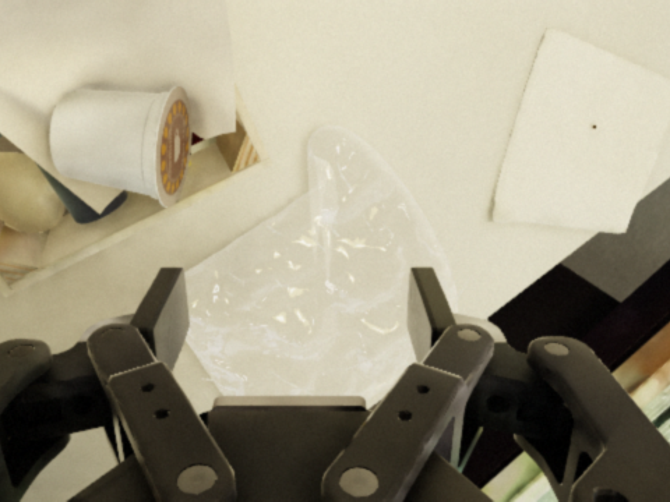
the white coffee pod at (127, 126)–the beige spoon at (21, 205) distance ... 3.9 inches.
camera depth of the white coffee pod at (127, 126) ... 9.0 inches.
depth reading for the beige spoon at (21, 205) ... 11.4 inches.
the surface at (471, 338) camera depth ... 5.5 inches.
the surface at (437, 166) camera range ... 14.7 inches.
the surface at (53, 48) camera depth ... 9.0 inches.
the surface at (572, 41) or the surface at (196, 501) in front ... The surface at (196, 501).
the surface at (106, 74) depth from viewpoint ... 9.7 inches.
